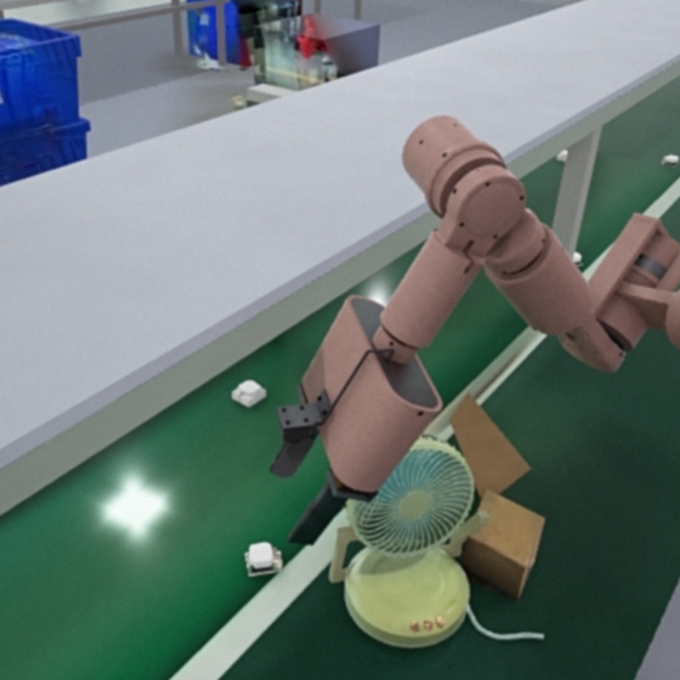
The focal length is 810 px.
* **viewer distance to the circuit board @ [273, 561]:** 101.5 cm
* **spatial distance the circuit board @ [273, 561] to the surface at [306, 357]:** 48.9 cm
* **lens-to-surface at [306, 357] distance:** 143.5 cm
* **viewer distance to the brown cardboard box @ [511, 524]:** 99.1 cm
